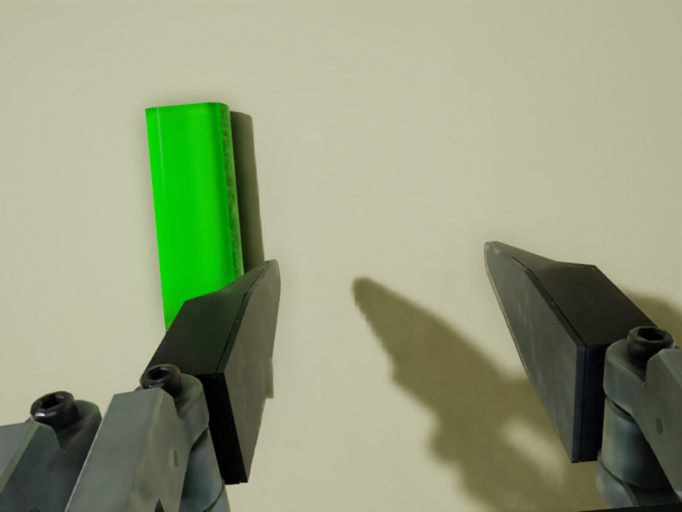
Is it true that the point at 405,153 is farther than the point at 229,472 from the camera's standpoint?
Yes

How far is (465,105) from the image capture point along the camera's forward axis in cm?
16.7

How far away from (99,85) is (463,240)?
117 millimetres

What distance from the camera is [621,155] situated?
6.49 inches

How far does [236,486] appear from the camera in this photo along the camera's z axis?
175mm

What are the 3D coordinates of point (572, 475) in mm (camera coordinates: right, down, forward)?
(67, 63, 169)

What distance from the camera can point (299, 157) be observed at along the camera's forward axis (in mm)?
171

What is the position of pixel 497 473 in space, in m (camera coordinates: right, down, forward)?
(0.045, 0.063, 0.170)

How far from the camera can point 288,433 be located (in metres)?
0.173

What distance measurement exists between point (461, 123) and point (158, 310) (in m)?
0.104

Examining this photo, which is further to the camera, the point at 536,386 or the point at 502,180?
the point at 502,180

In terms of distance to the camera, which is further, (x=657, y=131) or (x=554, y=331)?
(x=657, y=131)

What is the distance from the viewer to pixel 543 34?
16.5 centimetres

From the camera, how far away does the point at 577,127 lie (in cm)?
16.5

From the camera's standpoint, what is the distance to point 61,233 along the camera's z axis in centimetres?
17.6

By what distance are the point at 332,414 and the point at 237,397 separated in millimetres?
87

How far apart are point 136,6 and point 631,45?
14.3cm

